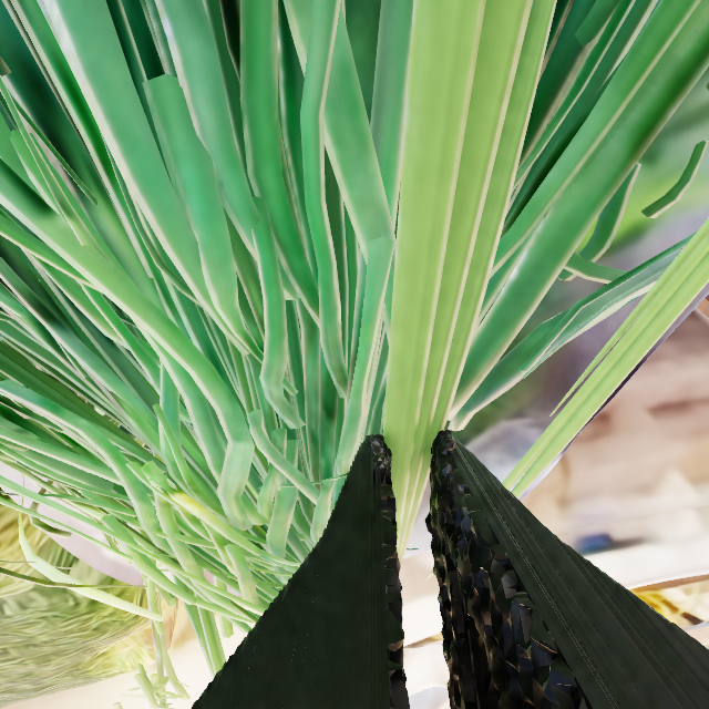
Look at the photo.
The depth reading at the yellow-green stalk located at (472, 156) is 51 millimetres.
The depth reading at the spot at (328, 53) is 76 millimetres.
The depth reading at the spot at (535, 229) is 130 millimetres.
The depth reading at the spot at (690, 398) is 484 millimetres.
